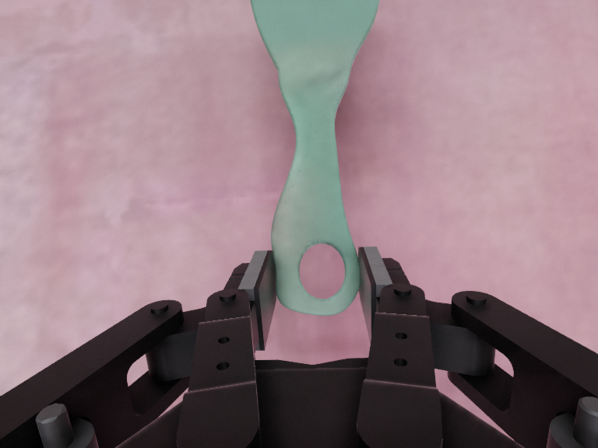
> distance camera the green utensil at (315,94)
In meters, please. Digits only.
0.169
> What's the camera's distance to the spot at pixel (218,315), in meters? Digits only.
0.106
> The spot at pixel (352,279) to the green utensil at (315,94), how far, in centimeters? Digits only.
8.0
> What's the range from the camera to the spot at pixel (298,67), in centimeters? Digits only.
17.3
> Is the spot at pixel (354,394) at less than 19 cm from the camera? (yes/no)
Yes
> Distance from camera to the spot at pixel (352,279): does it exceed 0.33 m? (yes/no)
No
